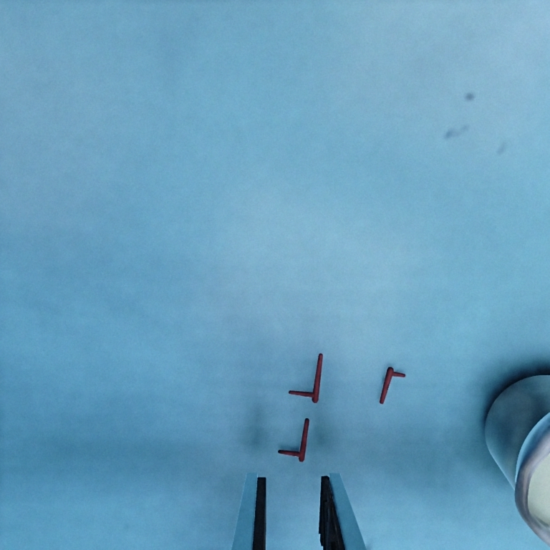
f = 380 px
[INFO] point (340, 465) distance from viewpoint: 157 mm
[INFO] point (119, 228) to point (340, 465) dist: 130 mm
[INFO] depth diff point (30, 535) - point (535, 9): 27 mm
[INFO] greater camera distance (point (265, 462), point (330, 511)): point (265, 462)
[INFO] point (119, 228) observed depth: 146 mm
